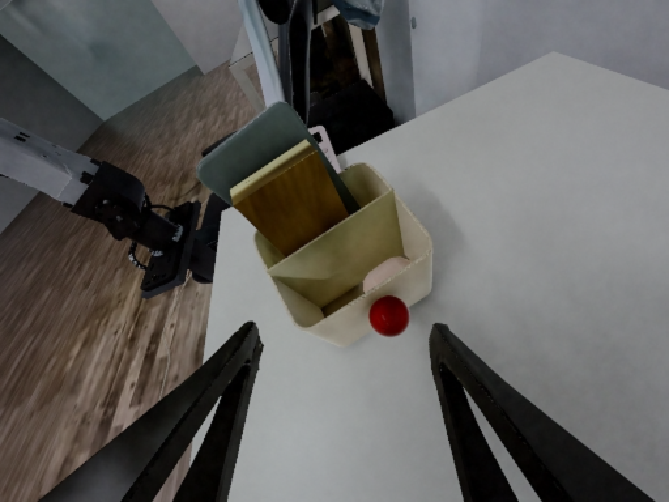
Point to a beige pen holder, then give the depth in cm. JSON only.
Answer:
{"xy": [312, 301], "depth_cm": 23.9}

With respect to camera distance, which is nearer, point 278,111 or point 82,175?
point 278,111

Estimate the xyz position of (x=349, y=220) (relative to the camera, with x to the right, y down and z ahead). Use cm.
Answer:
(1.2, -2.4, 17.7)

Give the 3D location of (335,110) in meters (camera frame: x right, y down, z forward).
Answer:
(0.003, -0.644, 1.038)

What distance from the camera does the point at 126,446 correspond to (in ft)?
0.16

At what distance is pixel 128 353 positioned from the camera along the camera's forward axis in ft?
4.75

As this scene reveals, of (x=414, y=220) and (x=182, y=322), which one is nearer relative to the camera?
(x=414, y=220)

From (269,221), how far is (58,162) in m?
0.35

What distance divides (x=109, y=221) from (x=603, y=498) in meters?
0.50

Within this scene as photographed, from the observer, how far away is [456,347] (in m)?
0.08

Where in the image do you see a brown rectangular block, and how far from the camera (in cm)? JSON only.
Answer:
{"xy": [306, 212], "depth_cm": 16.8}

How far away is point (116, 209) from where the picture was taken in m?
0.34

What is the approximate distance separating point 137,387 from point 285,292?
170.0cm

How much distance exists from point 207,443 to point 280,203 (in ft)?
0.41

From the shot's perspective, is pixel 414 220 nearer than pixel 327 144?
Yes

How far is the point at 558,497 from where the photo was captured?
4.2 cm

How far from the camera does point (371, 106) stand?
3.094 feet

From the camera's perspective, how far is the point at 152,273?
40.3cm

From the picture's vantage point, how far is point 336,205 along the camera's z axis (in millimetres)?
175
